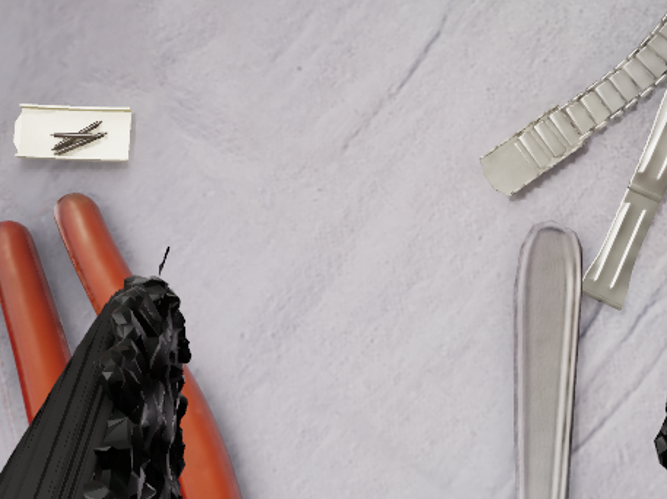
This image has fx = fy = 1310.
Does the orange handled pliers at (44, 368) appear on the left or right relative to the tool tip?
Left
Ignoring left-right and up-down, how far ahead of the fingers along the approach axis is the orange handled pliers at (44, 368)?
About 117 mm
Along the approach direction, how far is the silver knife past the fingertips?
About 112 mm
